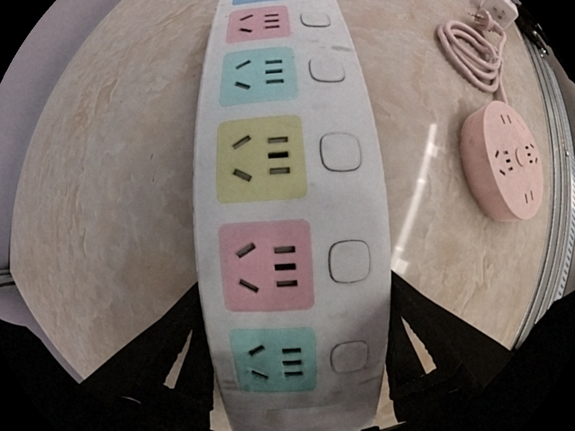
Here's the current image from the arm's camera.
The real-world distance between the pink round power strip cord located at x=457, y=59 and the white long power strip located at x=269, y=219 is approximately 9.1 in.
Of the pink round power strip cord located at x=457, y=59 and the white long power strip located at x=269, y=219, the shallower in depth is the white long power strip.
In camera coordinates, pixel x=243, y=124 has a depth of 3.2 in.
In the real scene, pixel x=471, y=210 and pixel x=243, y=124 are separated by 6.8 in, point to point.
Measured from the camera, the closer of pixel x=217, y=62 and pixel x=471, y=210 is pixel x=217, y=62.
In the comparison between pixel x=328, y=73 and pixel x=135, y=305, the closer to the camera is pixel x=328, y=73.
